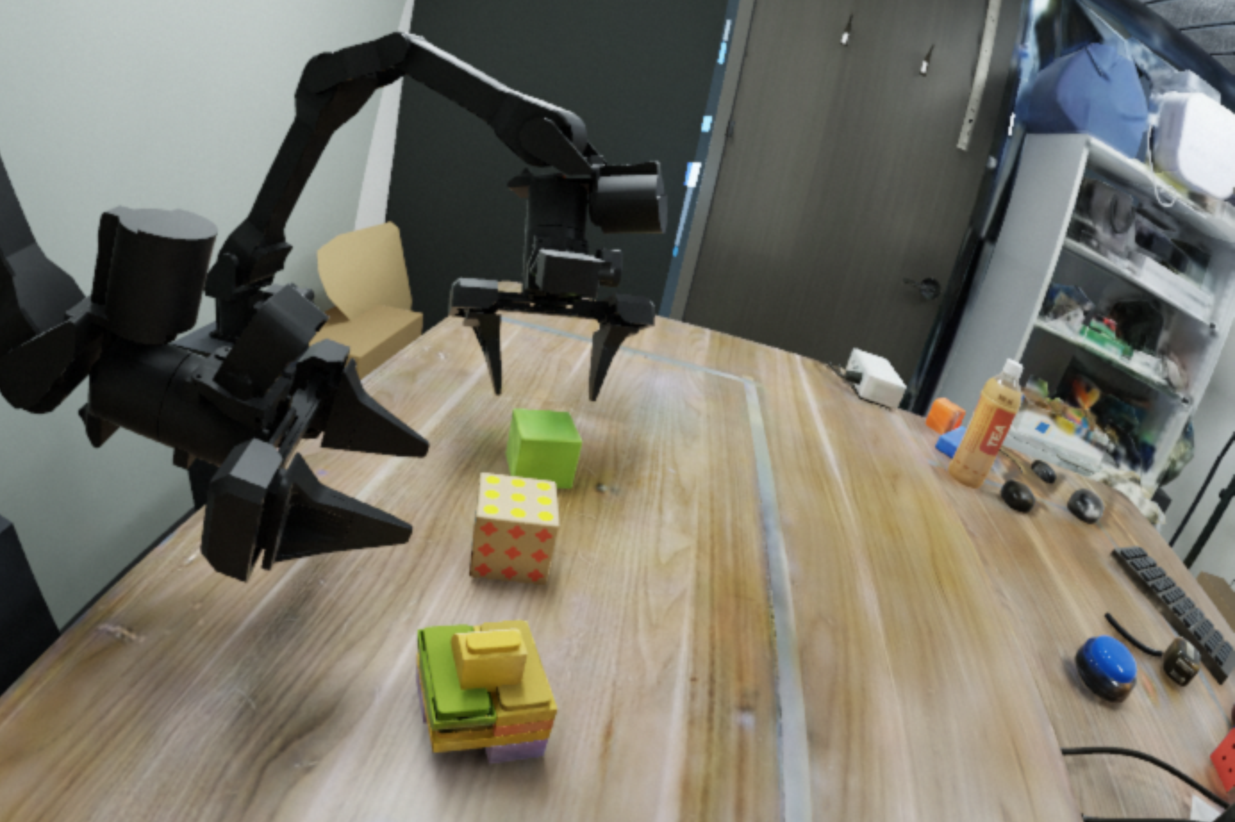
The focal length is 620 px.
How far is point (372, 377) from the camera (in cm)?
69.6
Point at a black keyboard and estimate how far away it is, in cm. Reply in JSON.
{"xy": [1168, 594], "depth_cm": 58.1}
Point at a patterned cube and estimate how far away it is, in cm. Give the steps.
Pixel: (513, 505)
Opposite edges: (509, 581), (521, 478)
Size in pixels = √((521 − 509)² + (581 − 478)²) = 104 px
Real size ≈ 7.7 cm
Distance from the camera = focal length × real size / size in pixels = 620 × 7.7 / 104 = 45.9 cm
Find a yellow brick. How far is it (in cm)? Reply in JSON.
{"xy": [477, 658], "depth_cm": 28.3}
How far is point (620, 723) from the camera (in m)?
0.351
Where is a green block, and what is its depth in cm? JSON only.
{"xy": [548, 437], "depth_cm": 53.3}
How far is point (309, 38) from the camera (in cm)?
139.4
